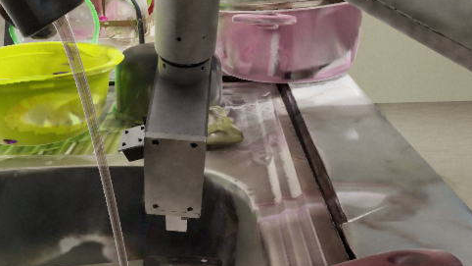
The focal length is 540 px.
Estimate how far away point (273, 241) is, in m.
0.439
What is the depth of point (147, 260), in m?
0.601
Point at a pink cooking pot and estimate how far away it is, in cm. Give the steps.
Position in the image: (325, 45)
Edges: (287, 8), (293, 83)
Size in the image = √((293 - 287)² + (83 - 8)²) = 75 px
Physical size ≈ 11.0 cm
Distance = focal length × physical size / size in the image = 540 × 11.0 / 75 = 79.2 cm
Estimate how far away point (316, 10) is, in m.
0.753
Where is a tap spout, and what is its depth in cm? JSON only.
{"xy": [29, 4], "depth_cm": 34.9}
